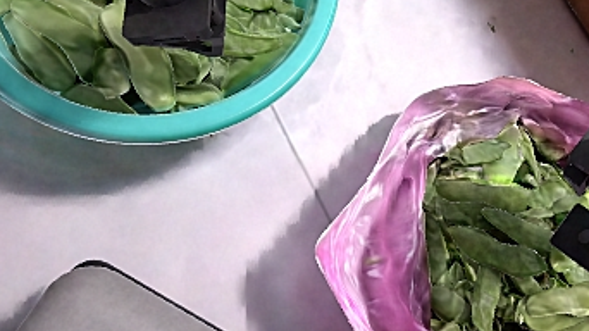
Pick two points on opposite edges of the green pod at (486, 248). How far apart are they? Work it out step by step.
Actual size ~ 10.5 cm
Edges: (449, 233), (543, 272)
Size in the image = sqrt((543 - 449)**2 + (272 - 233)**2) = 102 px
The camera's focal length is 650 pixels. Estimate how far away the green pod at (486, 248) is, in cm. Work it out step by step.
Depth = focal length * actual size / size in the image = 650 * 10.5 / 102 = 66.9 cm
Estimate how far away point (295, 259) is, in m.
0.75
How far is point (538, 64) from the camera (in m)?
0.94
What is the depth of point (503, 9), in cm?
96.3
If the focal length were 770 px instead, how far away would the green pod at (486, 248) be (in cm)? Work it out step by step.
Depth = focal length * actual size / size in the image = 770 * 10.5 / 102 = 79.3 cm
